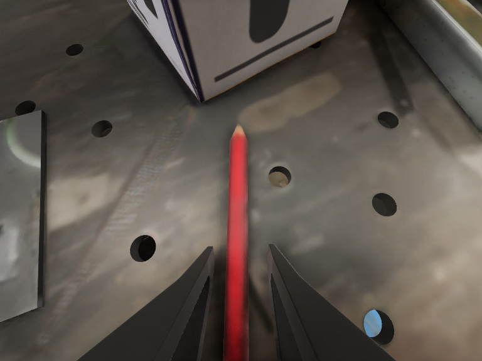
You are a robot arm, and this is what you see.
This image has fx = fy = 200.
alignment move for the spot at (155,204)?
Roughly 5.7 centimeters left and 1.5 centimeters up.
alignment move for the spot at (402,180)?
Roughly 11.1 centimeters right and 2.8 centimeters up.
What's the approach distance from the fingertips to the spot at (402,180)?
I'd say 4.2 centimeters.
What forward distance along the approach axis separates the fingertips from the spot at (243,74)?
Approx. 9.7 centimeters.
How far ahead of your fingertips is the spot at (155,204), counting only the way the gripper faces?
Around 2.7 centimeters to go.
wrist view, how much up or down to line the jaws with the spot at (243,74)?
Estimate: 9.6 centimeters up.
